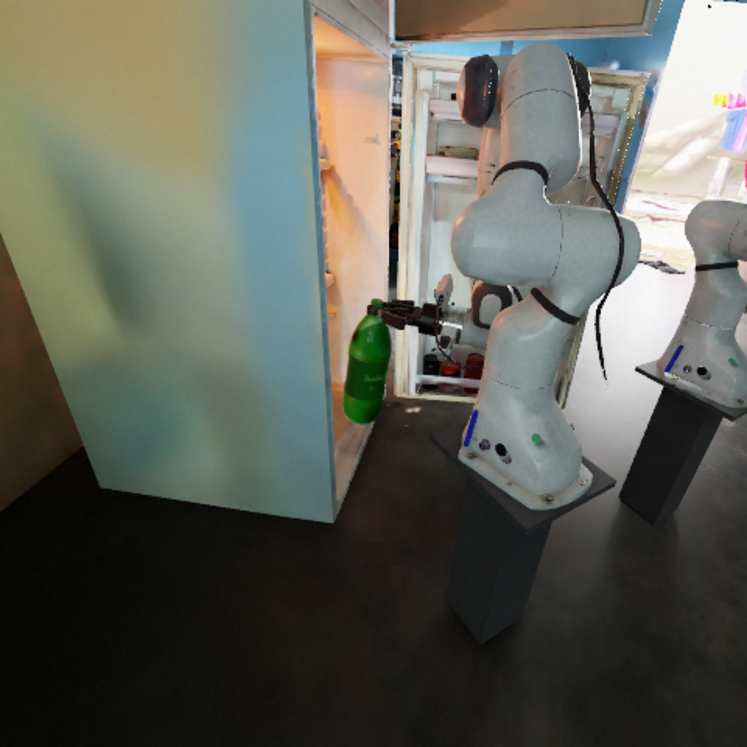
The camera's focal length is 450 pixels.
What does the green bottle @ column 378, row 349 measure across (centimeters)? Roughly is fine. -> For the green bottle @ column 378, row 349, the width is 10 cm.
